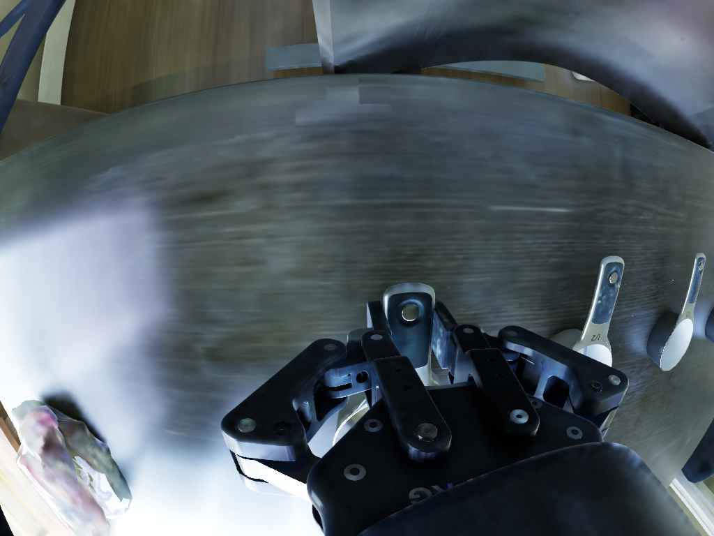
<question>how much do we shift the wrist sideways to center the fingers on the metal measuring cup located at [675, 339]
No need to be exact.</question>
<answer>Right by 35 centimeters.</answer>
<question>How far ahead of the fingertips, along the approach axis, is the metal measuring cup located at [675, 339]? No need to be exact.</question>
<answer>Approx. 3 centimeters.</answer>
